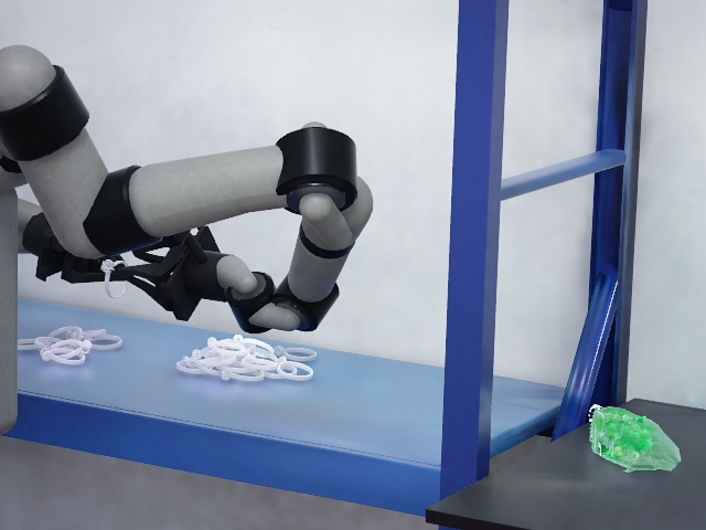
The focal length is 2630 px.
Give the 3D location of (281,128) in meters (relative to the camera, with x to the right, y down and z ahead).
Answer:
(-0.091, -0.174, 3.350)

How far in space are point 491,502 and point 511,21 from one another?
70.0cm

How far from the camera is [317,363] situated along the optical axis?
3.286 metres

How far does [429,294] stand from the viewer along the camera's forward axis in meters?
3.285

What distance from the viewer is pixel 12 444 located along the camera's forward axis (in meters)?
3.648

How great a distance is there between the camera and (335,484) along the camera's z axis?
2.910m

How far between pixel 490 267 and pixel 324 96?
596 mm

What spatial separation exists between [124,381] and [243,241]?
319mm

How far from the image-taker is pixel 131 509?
3.567 meters

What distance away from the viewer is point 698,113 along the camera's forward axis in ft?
10.070

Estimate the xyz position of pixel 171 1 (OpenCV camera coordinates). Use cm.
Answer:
(-23.5, -34.0, 339.9)

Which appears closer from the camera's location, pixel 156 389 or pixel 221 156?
pixel 221 156

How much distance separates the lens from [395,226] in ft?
10.803

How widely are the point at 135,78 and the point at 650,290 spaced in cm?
76.2

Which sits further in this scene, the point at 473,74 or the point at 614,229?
the point at 614,229

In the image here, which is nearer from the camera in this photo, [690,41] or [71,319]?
[690,41]

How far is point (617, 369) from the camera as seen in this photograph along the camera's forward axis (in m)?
3.139

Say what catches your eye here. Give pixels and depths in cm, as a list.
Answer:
- closed white ring [212,342]: 326.3 cm
- white plastic ring [46,357]: 324.4 cm
